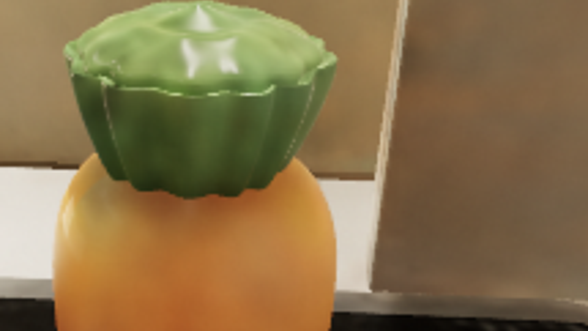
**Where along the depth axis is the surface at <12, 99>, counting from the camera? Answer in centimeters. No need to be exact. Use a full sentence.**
The depth of the surface at <12, 99> is 17 centimetres.

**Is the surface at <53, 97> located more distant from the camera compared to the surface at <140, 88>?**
Yes.

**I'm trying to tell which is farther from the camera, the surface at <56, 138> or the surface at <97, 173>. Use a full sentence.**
Measured from the camera, the farther of the surface at <56, 138> and the surface at <97, 173> is the surface at <56, 138>.

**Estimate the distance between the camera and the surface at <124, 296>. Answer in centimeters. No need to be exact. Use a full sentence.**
Looking through the camera, the surface at <124, 296> is about 10 centimetres away.

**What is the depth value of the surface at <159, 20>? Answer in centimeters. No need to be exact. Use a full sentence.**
The depth at the surface at <159, 20> is 11 centimetres.

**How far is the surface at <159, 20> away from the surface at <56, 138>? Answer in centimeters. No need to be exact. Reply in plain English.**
Straight-line distance, the surface at <159, 20> to the surface at <56, 138>: 8 centimetres.

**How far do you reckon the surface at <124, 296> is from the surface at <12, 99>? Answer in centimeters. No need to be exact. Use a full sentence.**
The direct distance between the surface at <124, 296> and the surface at <12, 99> works out to 8 centimetres.

